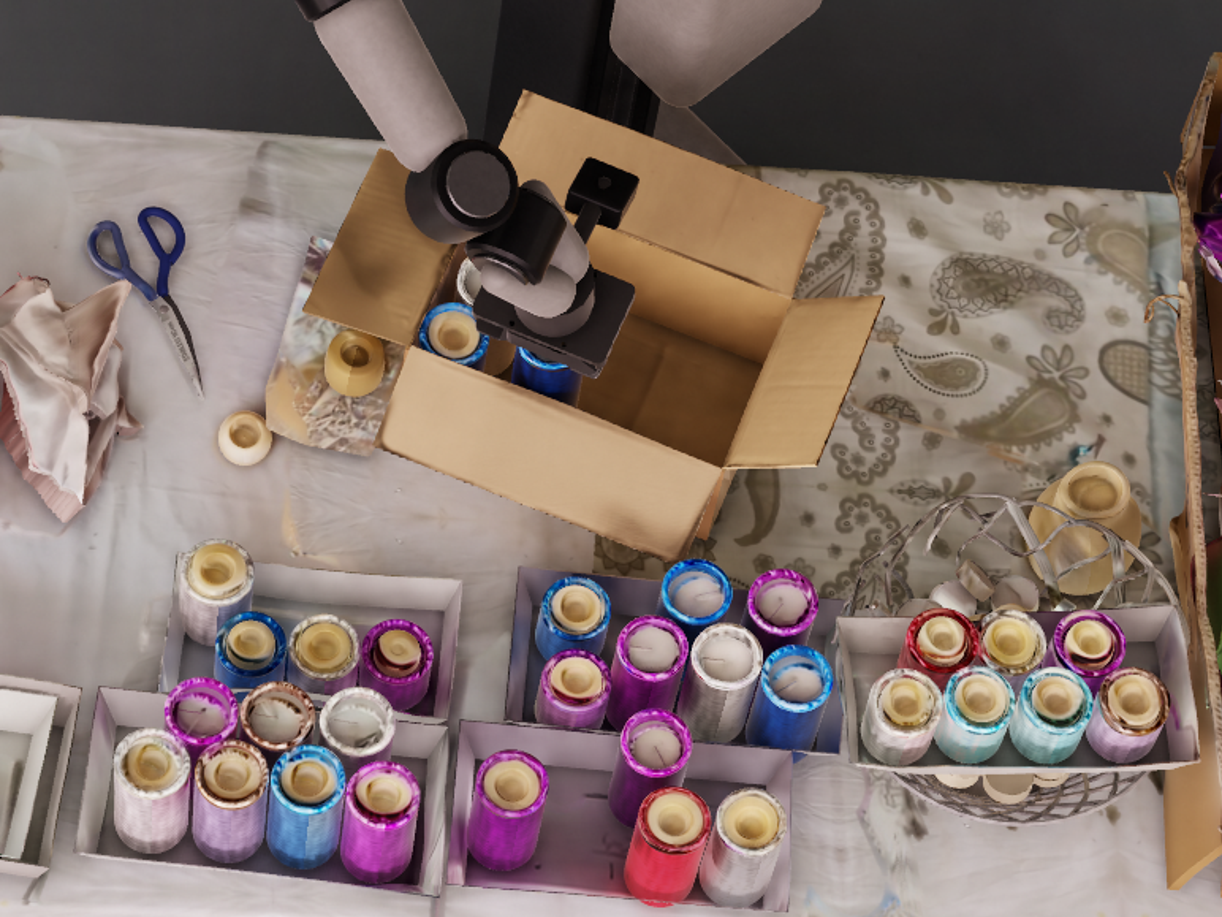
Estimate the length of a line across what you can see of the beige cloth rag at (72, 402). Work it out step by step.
Real span ≈ 15.9 cm
Edges: (72, 302), (72, 517)
Apparent span = 517 − 302 = 215 px
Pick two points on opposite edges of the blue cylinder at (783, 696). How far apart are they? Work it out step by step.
Real span ≈ 5.1 cm
Edges: (756, 688), (824, 708)
Apparent span = √((824 − 756)² + (708 − 688)²) = 71 px
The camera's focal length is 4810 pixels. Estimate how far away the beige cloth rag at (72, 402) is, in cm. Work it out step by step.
Distance = focal length × real span ÷ apparent span = 4810 × 15.9 ÷ 215 = 355.7 cm
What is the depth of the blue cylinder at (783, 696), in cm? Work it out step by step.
Distance = focal length × real span ÷ apparent span = 4810 × 5.1 ÷ 71 = 345.5 cm
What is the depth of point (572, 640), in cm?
350.1
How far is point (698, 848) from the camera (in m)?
3.39
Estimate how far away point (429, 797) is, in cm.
348.0
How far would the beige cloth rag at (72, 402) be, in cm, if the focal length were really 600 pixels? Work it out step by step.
Distance = focal length × real span ÷ apparent span = 600 × 15.9 ÷ 215 = 44.4 cm
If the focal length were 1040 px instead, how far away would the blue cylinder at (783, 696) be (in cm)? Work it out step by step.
Distance = focal length × real span ÷ apparent span = 1040 × 5.1 ÷ 71 = 74.7 cm
